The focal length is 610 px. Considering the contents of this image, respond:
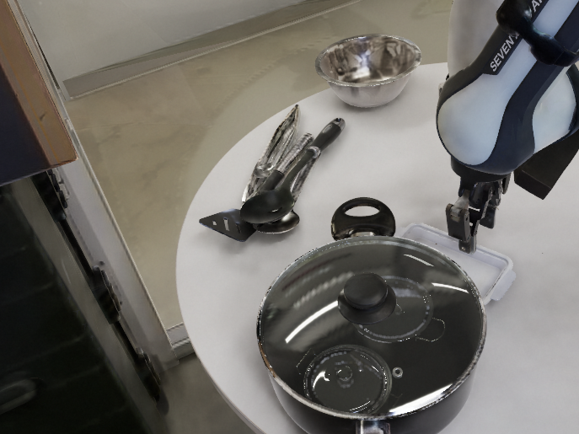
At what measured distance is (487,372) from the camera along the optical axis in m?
0.715

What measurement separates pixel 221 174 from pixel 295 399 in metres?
0.546

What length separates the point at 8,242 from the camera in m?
0.844

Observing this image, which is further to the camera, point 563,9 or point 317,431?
point 317,431

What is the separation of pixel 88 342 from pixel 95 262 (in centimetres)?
38.8

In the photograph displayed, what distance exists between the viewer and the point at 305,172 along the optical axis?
1046 millimetres

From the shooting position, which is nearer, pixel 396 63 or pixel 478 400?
pixel 478 400

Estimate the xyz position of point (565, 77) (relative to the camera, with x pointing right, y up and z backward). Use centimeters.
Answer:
(23.8, 12.0, -52.5)

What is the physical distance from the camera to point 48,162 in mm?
804

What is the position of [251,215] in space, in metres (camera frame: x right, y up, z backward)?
(-0.058, 0.003, -0.939)

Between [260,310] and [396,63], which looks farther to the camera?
[396,63]

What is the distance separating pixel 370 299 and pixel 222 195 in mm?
473

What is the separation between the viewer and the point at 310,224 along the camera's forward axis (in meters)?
0.950

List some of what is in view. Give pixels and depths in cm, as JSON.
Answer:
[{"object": "metal kitchen utensil", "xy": [262, 171], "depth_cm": 104.9}, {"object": "black kitchen utensil", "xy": [265, 205], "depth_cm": 98.2}, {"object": "steel bowl", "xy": [373, 59], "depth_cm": 123.5}]

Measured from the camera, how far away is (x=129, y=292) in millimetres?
1459

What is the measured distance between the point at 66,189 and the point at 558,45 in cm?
102.9

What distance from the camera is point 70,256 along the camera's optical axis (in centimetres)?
111.1

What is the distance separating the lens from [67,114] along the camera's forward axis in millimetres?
1173
